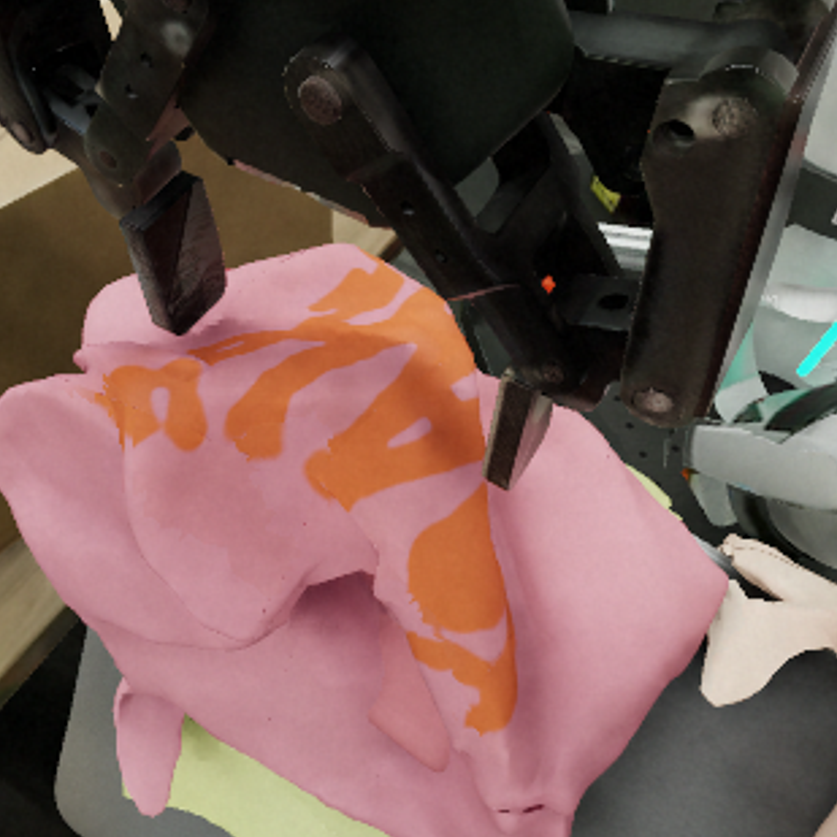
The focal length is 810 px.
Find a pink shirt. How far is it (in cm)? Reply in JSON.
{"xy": [223, 532], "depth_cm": 18.0}
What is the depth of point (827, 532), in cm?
36.1
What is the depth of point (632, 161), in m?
0.110
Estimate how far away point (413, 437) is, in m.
0.179
